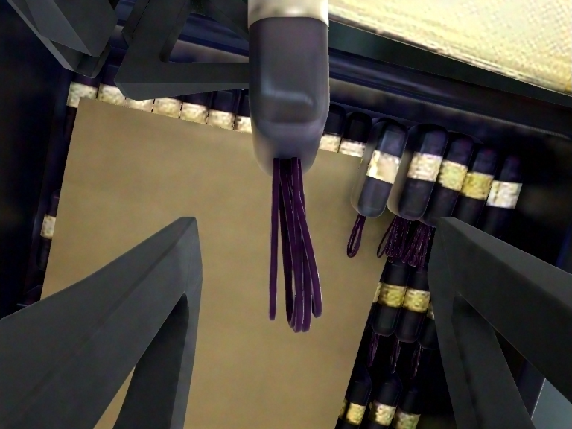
what depth is the spot at 519,356 at
A rough figure will do. Answer in a sentence.
Answer: In camera coordinates, the spot at 519,356 has a depth of 15 inches.
Where along the depth axis is the spot at 427,48, counting from the camera? A rough figure will do. Answer in a sentence.
Answer: In camera coordinates, the spot at 427,48 has a depth of 12 inches.
How far do you reckon the spot at 28,112 is from the spot at 427,48? A rough figure will do. Answer in a sentence.
Answer: The distance of the spot at 28,112 from the spot at 427,48 is about 14 inches.
Could you work out the distance between the spot at 354,274 and the spot at 519,356? A rough figure will do. Answer in a sentence.
Answer: Going straight from the spot at 354,274 to the spot at 519,356 covers 7 inches.
Of the spot at 8,232 and the spot at 455,40, which sits deeper in the scene? Answer in a sentence.
Answer: Between the spot at 455,40 and the spot at 8,232, the one that lies farther from the camera is the spot at 8,232.
